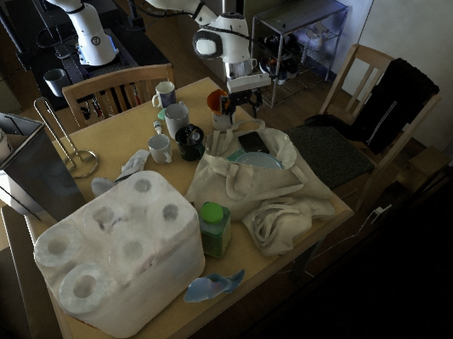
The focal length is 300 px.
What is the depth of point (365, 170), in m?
1.462
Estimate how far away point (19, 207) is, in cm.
91.1
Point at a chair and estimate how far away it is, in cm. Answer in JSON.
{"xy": [91, 83], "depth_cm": 125.3}
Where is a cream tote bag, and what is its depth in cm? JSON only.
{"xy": [213, 177], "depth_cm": 94.4}
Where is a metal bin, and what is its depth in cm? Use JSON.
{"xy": [54, 191], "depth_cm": 84.2}
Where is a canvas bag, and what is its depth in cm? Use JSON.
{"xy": [278, 213], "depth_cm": 84.0}
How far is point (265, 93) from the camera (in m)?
2.534
